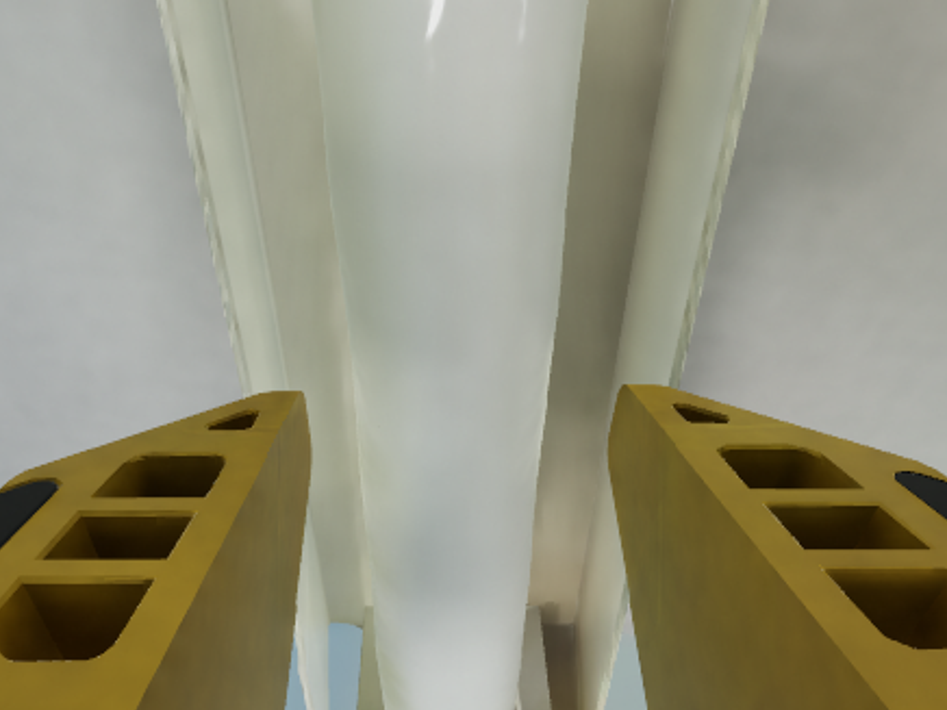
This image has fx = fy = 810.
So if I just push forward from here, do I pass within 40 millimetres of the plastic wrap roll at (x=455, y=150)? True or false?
true
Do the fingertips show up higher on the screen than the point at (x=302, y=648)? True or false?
true
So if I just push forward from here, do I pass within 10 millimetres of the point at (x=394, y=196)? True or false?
false
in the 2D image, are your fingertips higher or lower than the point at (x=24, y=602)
higher
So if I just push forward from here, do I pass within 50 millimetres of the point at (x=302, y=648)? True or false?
false
